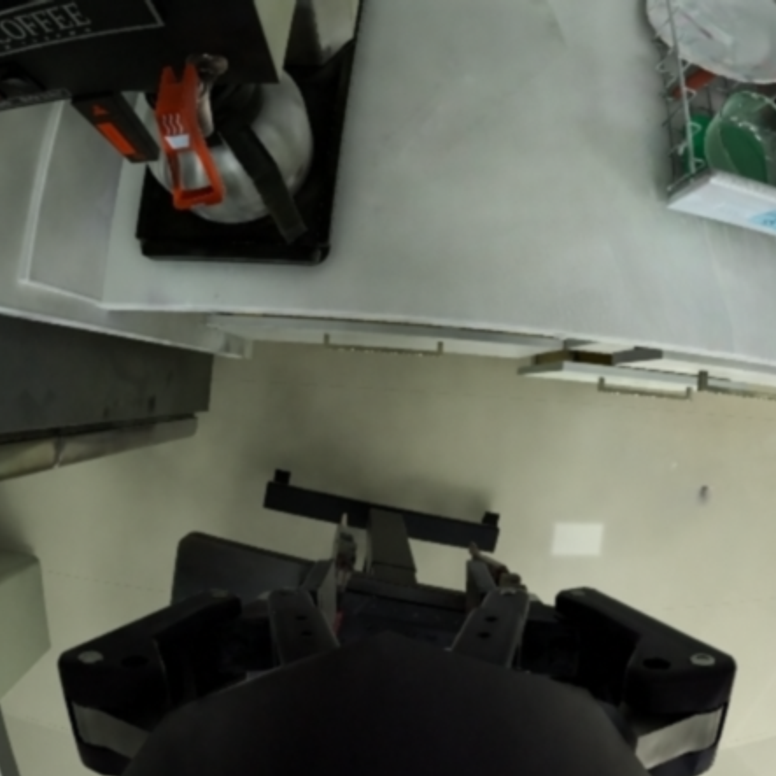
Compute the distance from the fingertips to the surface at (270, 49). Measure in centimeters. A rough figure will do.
23
